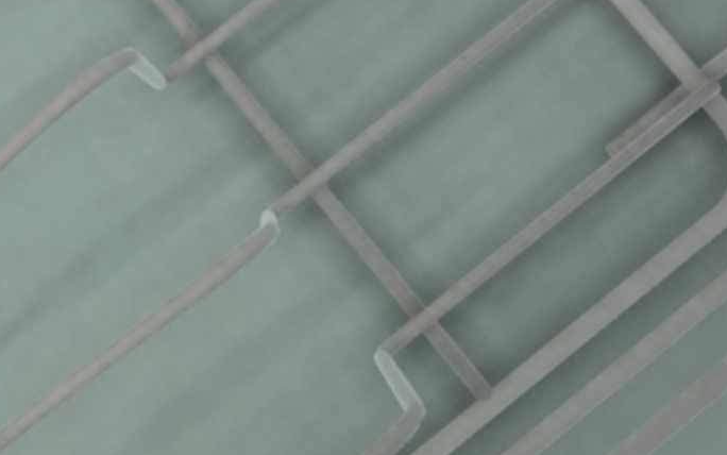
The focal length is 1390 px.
1. Is the spot at pixel 557,432 more than 400mm from where the picture was taken?
No.
2. How much distance lies between the spot at pixel 557,432 and the spot at pixel 723,369, point to point?
About 37mm, straight-line.
3. Kindly provide the distance between the spot at pixel 699,77 and the spot at pixel 711,74.
Straight line: 2mm.
4. The spot at pixel 545,1 and the spot at pixel 460,71: distance?
It comes to 19mm.
5. What's the range from the camera to the spot at pixel 699,77?
247mm, roughly.
6. For this image, determine the depth of the spot at pixel 545,1.
About 245mm.
7. What distance separates the spot at pixel 723,369 from the camera?
Depth: 174mm.
8. Along the viewing direction, how far away is the spot at pixel 460,71?
I'd say 243mm.
